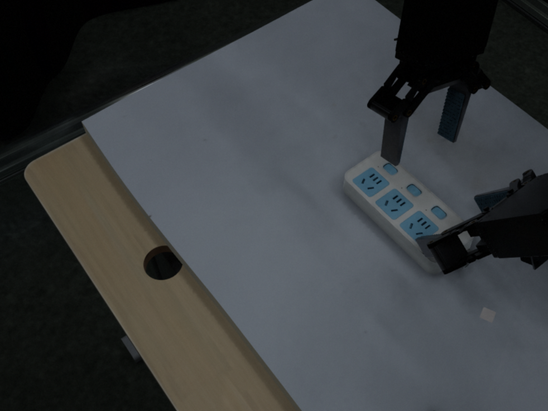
The range from the camera to the spot at pixel 80,257 is 84 cm.
The distance between the lens and the spot at pixel 0,337 is 145 cm.
Of the spot at pixel 137,222 and the spot at pixel 54,236, the shallower in depth is the spot at pixel 137,222.
Measured from the camera, the spot at pixel 160,290 is 81 cm away.
